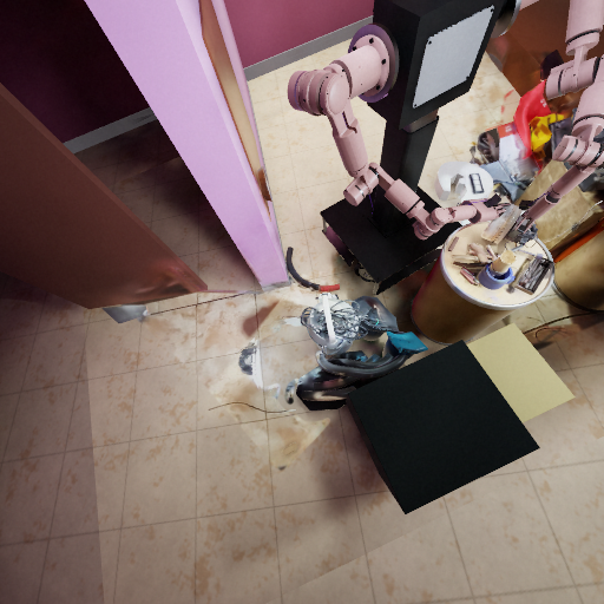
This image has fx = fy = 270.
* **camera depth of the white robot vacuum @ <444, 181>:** 1.87 meters
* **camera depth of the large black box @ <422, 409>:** 0.87 meters
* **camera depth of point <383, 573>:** 1.20 meters
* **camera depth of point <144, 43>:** 0.62 meters
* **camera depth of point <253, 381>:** 1.60 meters
